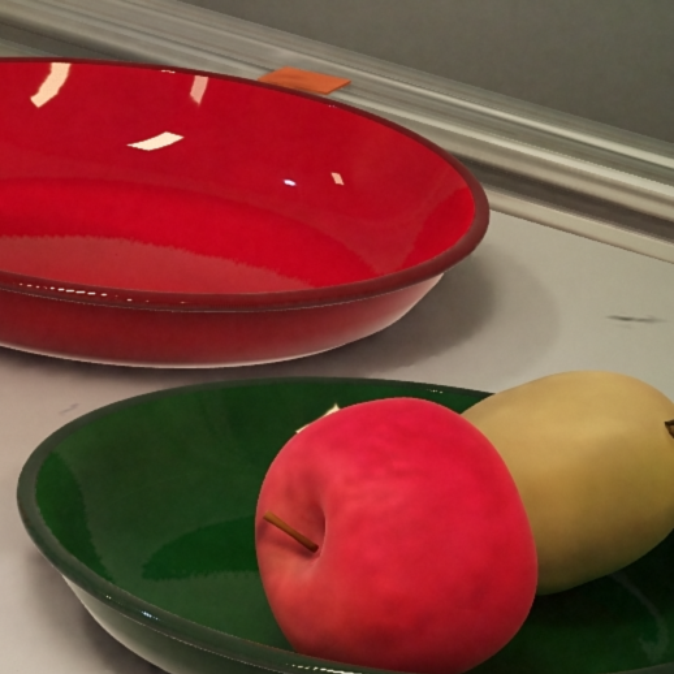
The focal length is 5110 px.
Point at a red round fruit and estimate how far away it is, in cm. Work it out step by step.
Position in the image: (362, 496)
Opposite edges: (255, 537), (533, 537)
Size in the image = 533 - 255 = 278 px
True size ~ 7.6 cm
Distance from the camera = focal length * true size / size in the image = 5110 * 7.6 / 278 = 139.7 cm
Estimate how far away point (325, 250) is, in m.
1.770
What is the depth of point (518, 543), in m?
1.390
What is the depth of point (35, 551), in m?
1.498
